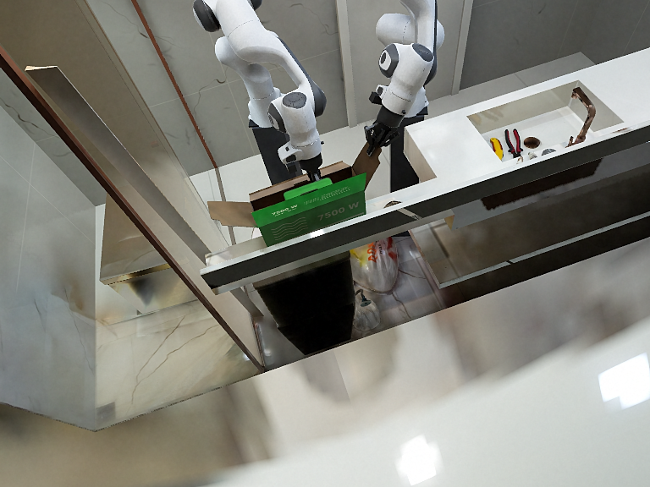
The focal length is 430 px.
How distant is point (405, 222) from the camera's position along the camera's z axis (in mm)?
1505

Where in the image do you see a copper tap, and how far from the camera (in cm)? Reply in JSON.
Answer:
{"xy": [585, 100], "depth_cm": 144.7}

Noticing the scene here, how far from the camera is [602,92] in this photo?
173.6 centimetres

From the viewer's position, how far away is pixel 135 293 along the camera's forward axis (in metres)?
2.303

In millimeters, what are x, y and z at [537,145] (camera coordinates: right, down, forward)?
(895, -411, 1793)

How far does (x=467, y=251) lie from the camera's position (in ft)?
6.875

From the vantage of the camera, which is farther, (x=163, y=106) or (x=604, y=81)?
(x=163, y=106)

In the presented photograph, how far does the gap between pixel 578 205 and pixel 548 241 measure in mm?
287

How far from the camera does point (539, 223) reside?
2.129m

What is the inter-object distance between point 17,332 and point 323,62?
7.144 feet

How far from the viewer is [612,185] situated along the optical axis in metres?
2.196

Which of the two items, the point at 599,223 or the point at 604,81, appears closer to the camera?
the point at 604,81

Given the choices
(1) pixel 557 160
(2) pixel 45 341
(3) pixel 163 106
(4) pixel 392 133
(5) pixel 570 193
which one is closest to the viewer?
(4) pixel 392 133

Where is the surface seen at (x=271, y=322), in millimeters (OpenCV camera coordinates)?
(-298, 438, 2362)

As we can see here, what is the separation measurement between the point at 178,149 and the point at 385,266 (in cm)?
160.3

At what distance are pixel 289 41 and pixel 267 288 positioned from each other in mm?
1623

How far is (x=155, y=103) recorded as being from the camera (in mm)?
2547

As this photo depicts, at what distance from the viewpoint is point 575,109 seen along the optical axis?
1868mm
